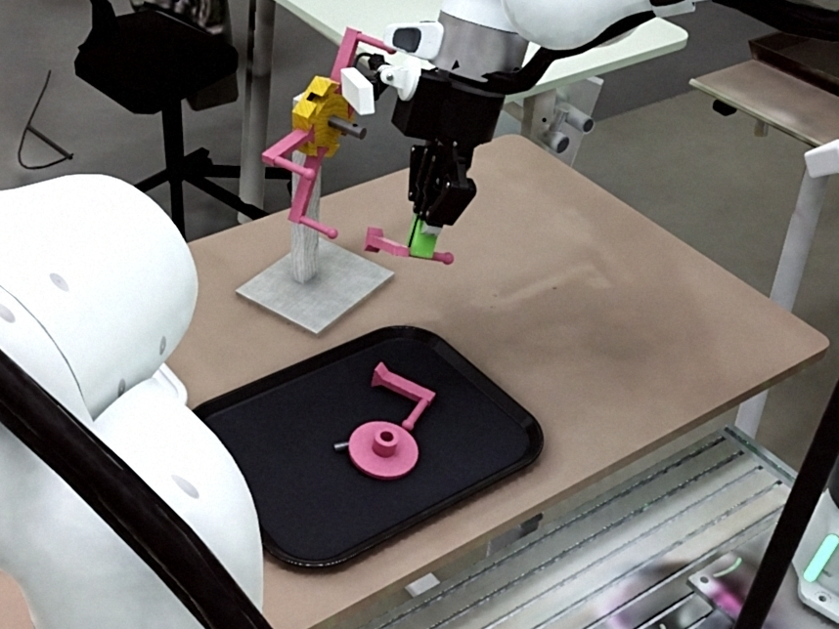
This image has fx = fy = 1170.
Between the stand at (303, 275) and the pink disc at (366, 448), the greater distance from the camera belongs to the stand.
A gripper closing on the pink disc at (366, 448) needs an opening of about 0.07 m.
The straight-line distance between the pink disc at (366, 448) and the stand at (303, 275) is 0.31 m.
